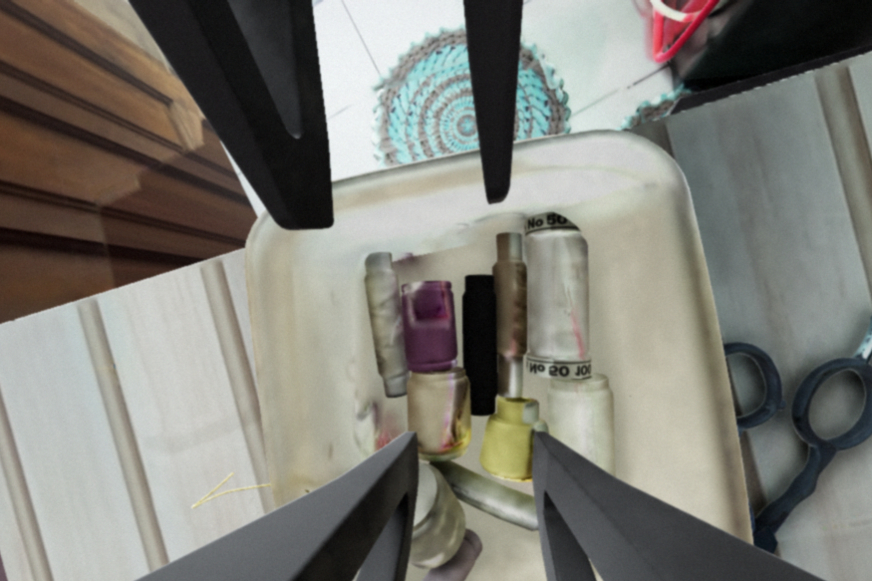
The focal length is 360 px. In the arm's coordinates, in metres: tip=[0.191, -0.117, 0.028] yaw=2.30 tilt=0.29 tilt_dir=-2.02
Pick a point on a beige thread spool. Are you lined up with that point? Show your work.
Beige thread spool: at (432, 415)
Going straight down, the gripper lands at: (486, 412)
Error right in the picture ≈ -0.016 m
Error up in the picture ≈ 0.005 m
Picture right, in the arm's axes = (cos(yaw), sin(yaw)) = (cos(2.30), sin(2.30)) = (-0.666, 0.746)
Picture up, in the arm's axes = (-sin(yaw), cos(yaw)) = (-0.746, -0.666)
Move = error right * picture right + error up * picture up = -0.016 * (-0.666, 0.746) + 0.005 * (-0.746, -0.666) = (0.007, -0.015) m
Goal = tip + move = (0.191, -0.117) + (0.007, -0.015) = (0.198, -0.132) m
Distance to move = sqrt(0.007^2 + (-0.015)^2) = 0.017 m
Lined up (within 0.02 m)? 0.017 < 0.02, so yes
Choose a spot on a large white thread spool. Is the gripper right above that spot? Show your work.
Large white thread spool: at (569, 334)
Going straight down, the gripper lands at: (486, 412)
Error right in the picture ≈ 0.025 m
Error up in the picture ≈ 0.030 m
Picture right, in the arm's axes = (cos(yaw), sin(yaw)) = (cos(2.30), sin(2.30)) = (-0.666, 0.746)
Picture up, in the arm's axes = (-sin(yaw), cos(yaw)) = (-0.746, -0.666)
Move = error right * picture right + error up * picture up = 0.025 * (-0.666, 0.746) + 0.030 * (-0.746, -0.666) = (-0.039, -0.001) m
Goal = tip + move = (0.191, -0.117) + (-0.039, -0.001) = (0.152, -0.118) m
Distance to move = sqrt((-0.039)^2 + (-0.001)^2) = 0.039 m
Lined up (within 0.02 m)? 0.039 >= 0.02, so no
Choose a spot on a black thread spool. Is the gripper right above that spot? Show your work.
Black thread spool: at (477, 291)
Going straight down, the gripper lands at: (486, 412)
Error right in the picture ≈ -0.003 m
Error up in the picture ≈ 0.043 m
Picture right, in the arm's axes = (cos(yaw), sin(yaw)) = (cos(2.30), sin(2.30)) = (-0.666, 0.746)
Picture up, in the arm's axes = (-sin(yaw), cos(yaw)) = (-0.746, -0.666)
Move = error right * picture right + error up * picture up = -0.003 * (-0.666, 0.746) + 0.043 * (-0.746, -0.666) = (-0.030, -0.031) m
Goal = tip + move = (0.191, -0.117) + (-0.030, -0.031) = (0.161, -0.148) m
Distance to move = sqrt((-0.030)^2 + (-0.031)^2) = 0.043 m
Lined up (within 0.02 m)? 0.043 >= 0.02, so no
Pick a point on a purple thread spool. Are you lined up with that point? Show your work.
Purple thread spool: at (436, 336)
Going straight down, the gripper lands at: (486, 412)
Error right in the picture ≈ -0.015 m
Error up in the picture ≈ 0.028 m
Picture right, in the arm's axes = (cos(yaw), sin(yaw)) = (cos(2.30), sin(2.30)) = (-0.666, 0.746)
Picture up, in the arm's axes = (-sin(yaw), cos(yaw)) = (-0.746, -0.666)
Move = error right * picture right + error up * picture up = -0.015 * (-0.666, 0.746) + 0.028 * (-0.746, -0.666) = (-0.011, -0.030) m
Goal = tip + move = (0.191, -0.117) + (-0.011, -0.030) = (0.180, -0.147) m
Distance to move = sqrt((-0.011)^2 + (-0.030)^2) = 0.032 m
Lined up (within 0.02 m)? 0.032 >= 0.02, so no
